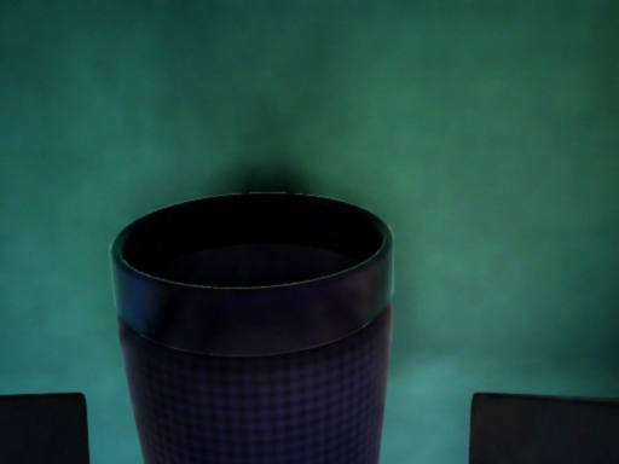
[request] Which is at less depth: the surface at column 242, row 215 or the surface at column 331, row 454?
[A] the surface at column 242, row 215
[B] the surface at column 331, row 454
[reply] [B]
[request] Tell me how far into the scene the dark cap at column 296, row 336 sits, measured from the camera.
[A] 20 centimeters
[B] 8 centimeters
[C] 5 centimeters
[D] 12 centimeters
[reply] [B]
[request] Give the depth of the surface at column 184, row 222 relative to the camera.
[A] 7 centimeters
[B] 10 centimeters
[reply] [B]
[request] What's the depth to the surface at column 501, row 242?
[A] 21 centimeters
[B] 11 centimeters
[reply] [B]
